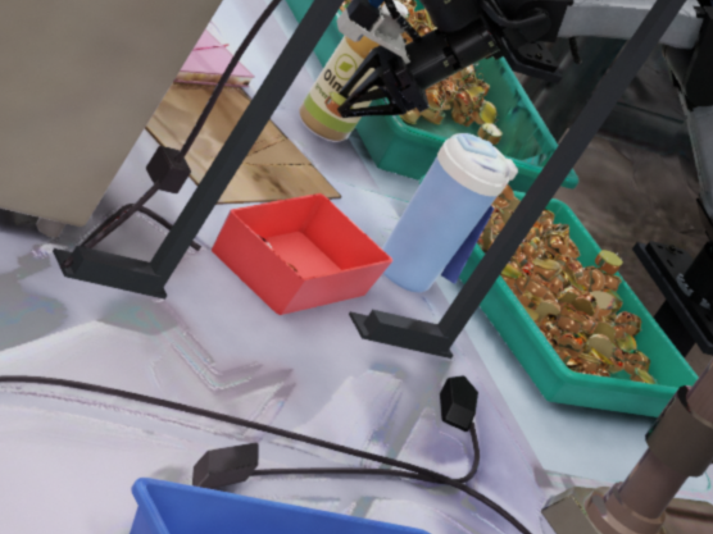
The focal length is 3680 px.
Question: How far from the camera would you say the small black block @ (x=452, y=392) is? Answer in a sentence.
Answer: The camera is 4.10 metres from the small black block @ (x=452, y=392).

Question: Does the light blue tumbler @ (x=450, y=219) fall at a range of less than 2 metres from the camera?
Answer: No.

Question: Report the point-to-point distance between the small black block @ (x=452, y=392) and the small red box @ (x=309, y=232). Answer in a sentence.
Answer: It's about 0.28 metres.

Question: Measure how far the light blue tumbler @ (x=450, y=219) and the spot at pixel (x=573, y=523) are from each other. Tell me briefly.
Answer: About 0.42 metres.

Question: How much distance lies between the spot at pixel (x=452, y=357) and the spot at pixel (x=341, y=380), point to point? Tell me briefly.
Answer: approx 0.22 metres

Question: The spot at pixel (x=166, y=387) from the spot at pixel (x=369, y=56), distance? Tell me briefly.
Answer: approx 0.70 metres

